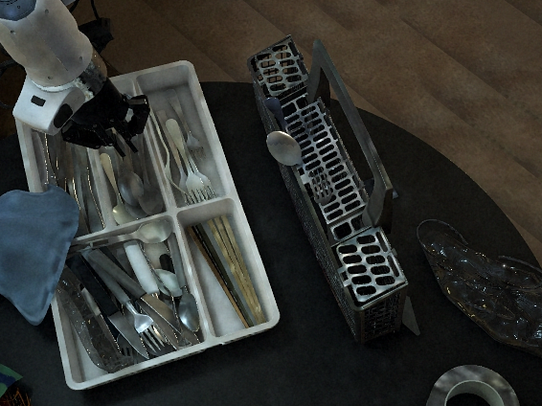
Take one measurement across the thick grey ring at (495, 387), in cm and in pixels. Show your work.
Physical size ≈ 10.5 cm
Edges: (433, 387), (512, 387)
Size in pixels = 512 − 433 = 79 px
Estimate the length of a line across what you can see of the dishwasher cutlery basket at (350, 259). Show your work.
Physical size ≈ 46.6 cm
Edges: (275, 43), (400, 324)
Size in pixels = √((400 − 275)² + (324 − 43)²) = 308 px
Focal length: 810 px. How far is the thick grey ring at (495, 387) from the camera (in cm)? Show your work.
Depth = focal length × physical size ÷ size in pixels = 810 × 10.5 ÷ 79 = 107.7 cm
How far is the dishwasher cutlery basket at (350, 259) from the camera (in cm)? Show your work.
Depth = focal length × physical size ÷ size in pixels = 810 × 46.6 ÷ 308 = 122.6 cm
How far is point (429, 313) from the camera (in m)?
1.174
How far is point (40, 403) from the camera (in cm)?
107.7
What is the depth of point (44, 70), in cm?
98.6
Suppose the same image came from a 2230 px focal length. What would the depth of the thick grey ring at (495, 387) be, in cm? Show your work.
Depth = focal length × physical size ÷ size in pixels = 2230 × 10.5 ÷ 79 = 296.4 cm
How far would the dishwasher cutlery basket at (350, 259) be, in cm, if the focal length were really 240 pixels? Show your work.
Depth = focal length × physical size ÷ size in pixels = 240 × 46.6 ÷ 308 = 36.3 cm
